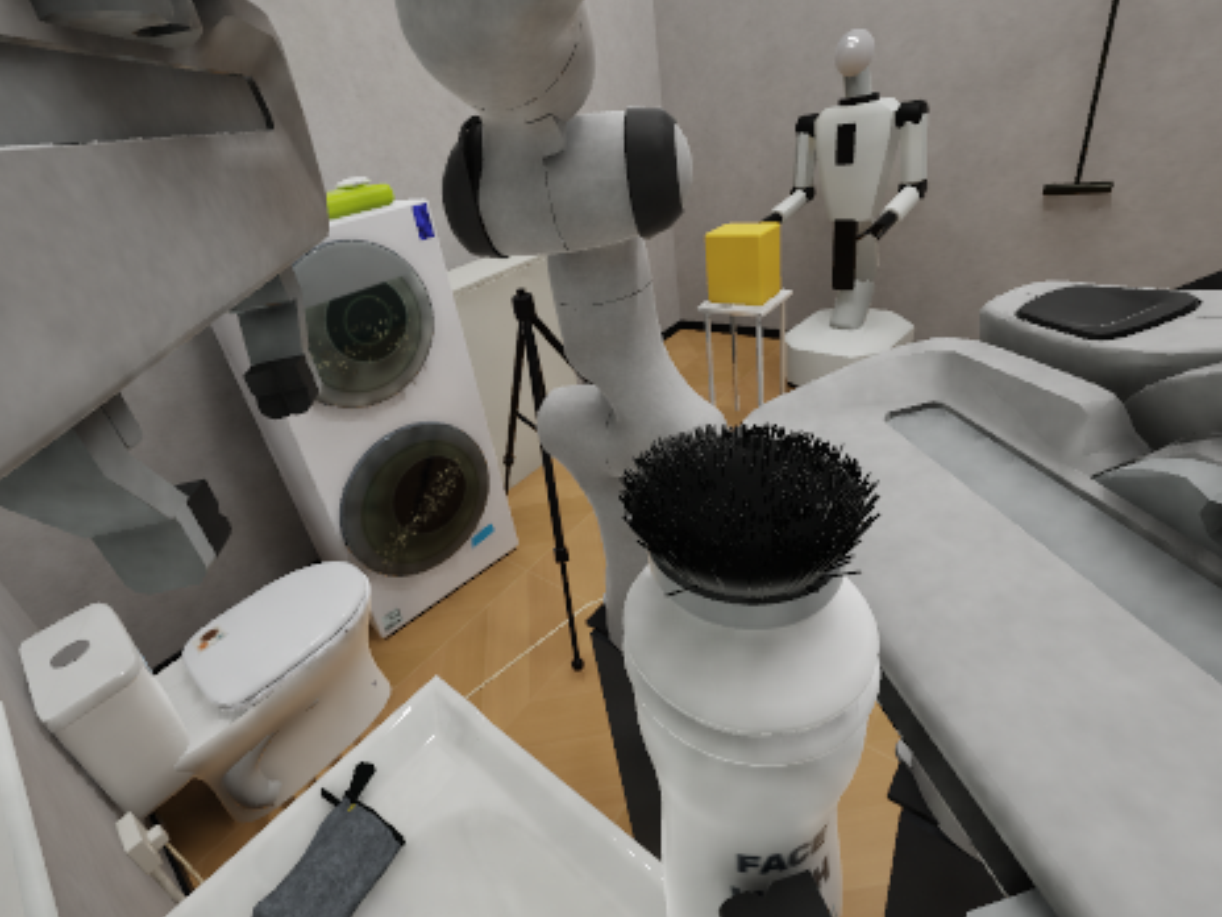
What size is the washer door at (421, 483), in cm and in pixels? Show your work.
True size ≈ 53.6 cm
Edge pixels: (376, 574), (451, 424)
Size in pixels = sqrt((451 - 376)^2 + (574 - 424)^2) = 168 px
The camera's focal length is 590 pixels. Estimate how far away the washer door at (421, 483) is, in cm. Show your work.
Distance from the camera = focal length * true size / size in pixels = 590 * 53.6 / 168 = 188.2 cm
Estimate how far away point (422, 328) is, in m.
1.775
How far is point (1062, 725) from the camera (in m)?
0.092
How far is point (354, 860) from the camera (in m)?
0.676
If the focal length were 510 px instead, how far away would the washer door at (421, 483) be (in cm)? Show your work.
Distance from the camera = focal length * true size / size in pixels = 510 * 53.6 / 168 = 162.7 cm
